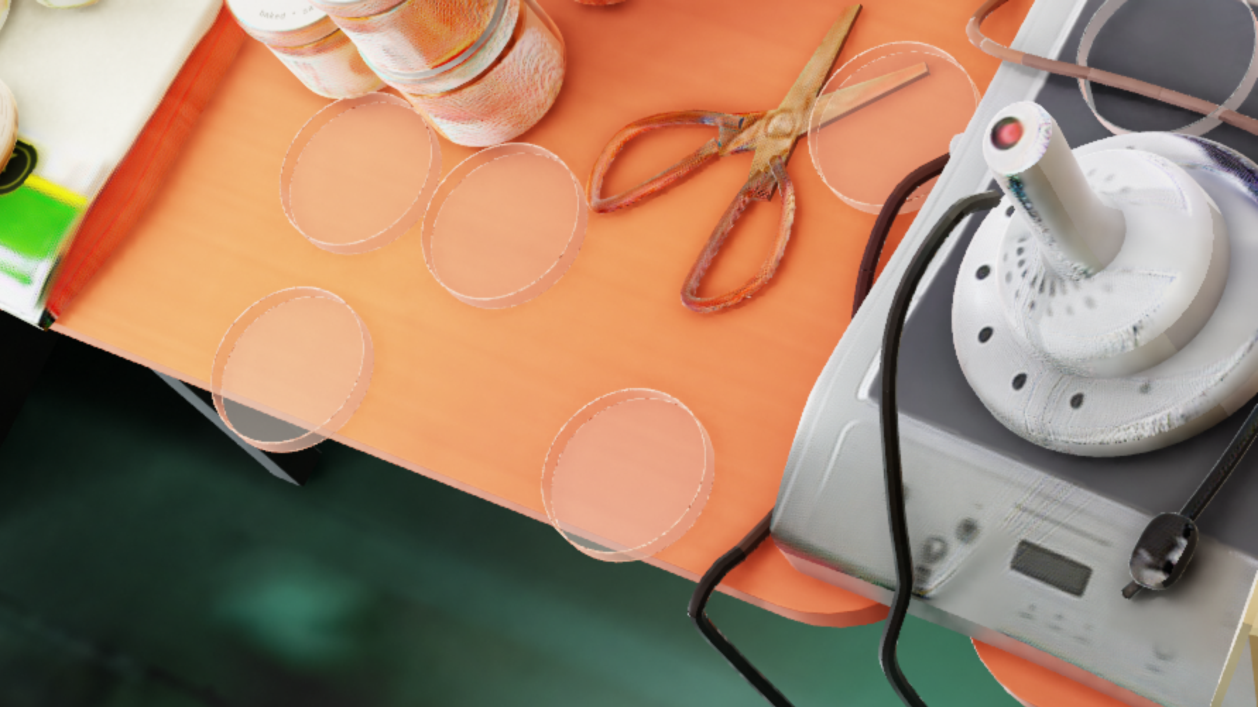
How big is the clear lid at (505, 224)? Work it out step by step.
True size ≈ 8.7 cm
Edges: (444, 286), (565, 164)
Size in pixels = √((565 − 444)² + (286 − 164)²) = 172 px
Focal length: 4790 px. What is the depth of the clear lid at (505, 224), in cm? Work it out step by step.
Depth = focal length × true size ÷ size in pixels = 4790 × 8.7 ÷ 172 = 242.3 cm
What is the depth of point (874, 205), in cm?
233.9
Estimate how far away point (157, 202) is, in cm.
253.6
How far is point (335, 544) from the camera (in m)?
3.304
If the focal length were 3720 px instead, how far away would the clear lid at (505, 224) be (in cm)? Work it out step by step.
Depth = focal length × true size ÷ size in pixels = 3720 × 8.7 ÷ 172 = 188.2 cm
